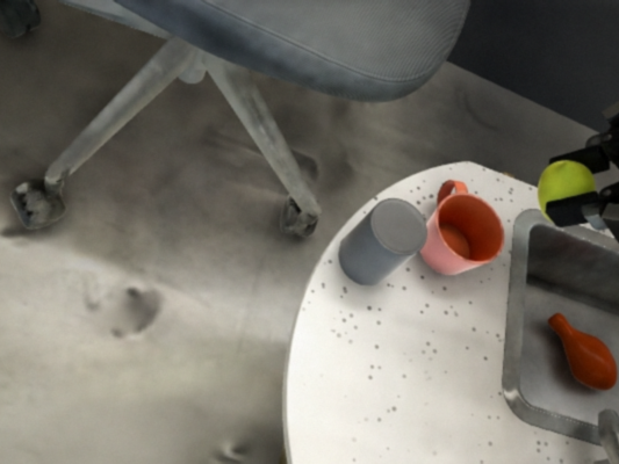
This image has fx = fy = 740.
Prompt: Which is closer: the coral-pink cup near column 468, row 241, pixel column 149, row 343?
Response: The coral-pink cup near column 468, row 241, it seems.

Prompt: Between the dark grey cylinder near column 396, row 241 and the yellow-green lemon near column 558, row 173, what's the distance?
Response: About 118 mm apart.

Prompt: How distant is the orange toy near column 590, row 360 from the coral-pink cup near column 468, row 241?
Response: Around 162 mm, point to point.

